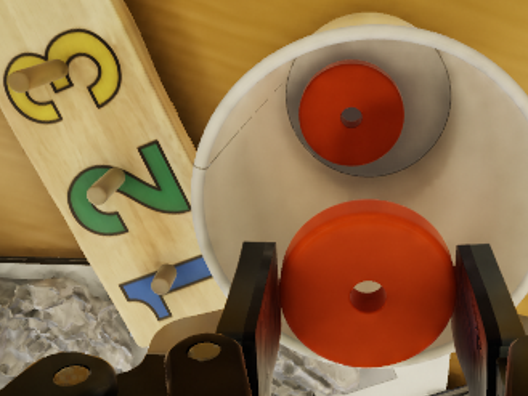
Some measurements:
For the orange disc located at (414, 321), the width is 3.7 cm.
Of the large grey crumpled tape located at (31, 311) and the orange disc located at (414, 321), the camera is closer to the orange disc.
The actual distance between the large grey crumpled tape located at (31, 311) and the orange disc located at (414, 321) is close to 19.4 cm.
